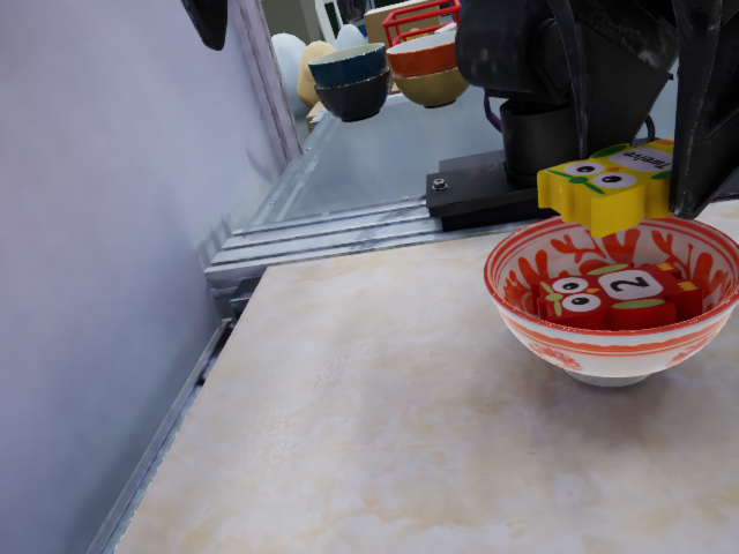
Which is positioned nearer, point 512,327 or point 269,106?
point 512,327

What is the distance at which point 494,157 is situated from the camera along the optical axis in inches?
20.89

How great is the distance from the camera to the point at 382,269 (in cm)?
43.2

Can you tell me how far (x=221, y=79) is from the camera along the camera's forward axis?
58.9 cm

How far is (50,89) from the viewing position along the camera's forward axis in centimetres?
34.1

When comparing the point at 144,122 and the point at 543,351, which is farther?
the point at 144,122

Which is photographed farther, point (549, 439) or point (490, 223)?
point (490, 223)

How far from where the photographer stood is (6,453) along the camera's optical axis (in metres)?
0.279

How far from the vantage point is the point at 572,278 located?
11.28 inches

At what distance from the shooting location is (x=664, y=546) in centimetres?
20.1

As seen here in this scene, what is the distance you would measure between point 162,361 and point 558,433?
299 mm

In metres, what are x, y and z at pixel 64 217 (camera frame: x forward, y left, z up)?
(0.339, 0.191, 0.037)

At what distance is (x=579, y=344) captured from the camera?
0.228 meters

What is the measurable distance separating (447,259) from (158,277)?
0.229m

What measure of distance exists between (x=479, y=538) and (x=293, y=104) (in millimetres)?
1703

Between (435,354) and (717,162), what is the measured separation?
17.4 cm

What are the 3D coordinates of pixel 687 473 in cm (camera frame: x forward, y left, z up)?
(22.4, -13.2, -8.2)

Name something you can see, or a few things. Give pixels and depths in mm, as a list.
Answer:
- dark blue bowl (363, 67): 774 mm
- yellow bowl (418, 91): 761 mm
- black bowl (349, 98): 793 mm
- yellow owl block (576, 189): 242 mm
- orange bowl (411, 53): 727 mm
